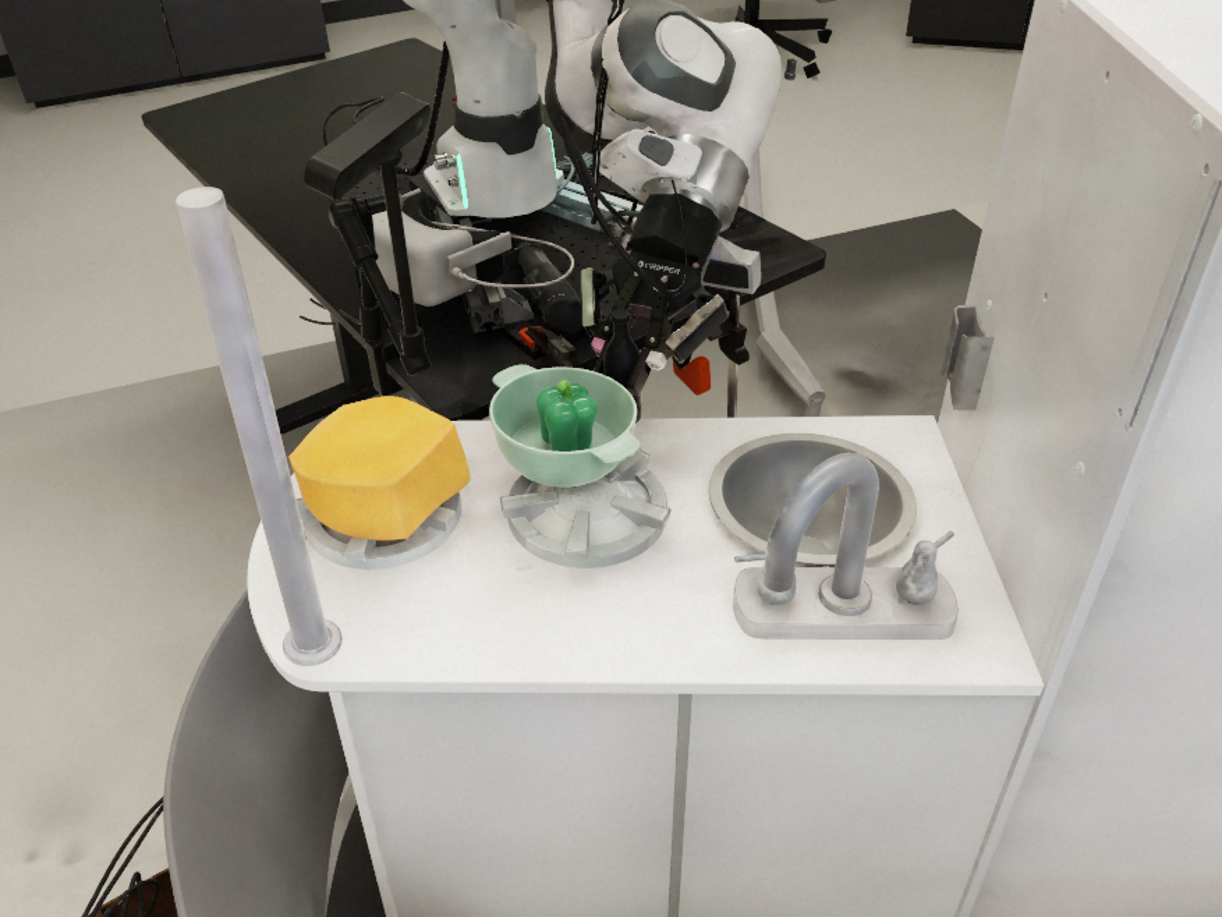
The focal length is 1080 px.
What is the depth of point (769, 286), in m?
1.422
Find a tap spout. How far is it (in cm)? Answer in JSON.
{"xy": [790, 513], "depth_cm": 66.3}
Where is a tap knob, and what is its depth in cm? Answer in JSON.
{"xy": [923, 570], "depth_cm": 75.1}
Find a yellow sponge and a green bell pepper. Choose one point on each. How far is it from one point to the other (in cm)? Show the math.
Yellow sponge: at (344, 456), depth ≈ 85.0 cm
Green bell pepper: at (576, 424), depth ≈ 85.9 cm
Gap across the image ≈ 18.5 cm
Depth gap = 85.9 − 85.0 = 0.9 cm
Distance = √(gap across the image² + depth gap²) = √(18.5² + 0.9²) = 18.5 cm
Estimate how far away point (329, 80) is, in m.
2.142
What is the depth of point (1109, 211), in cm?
62.7
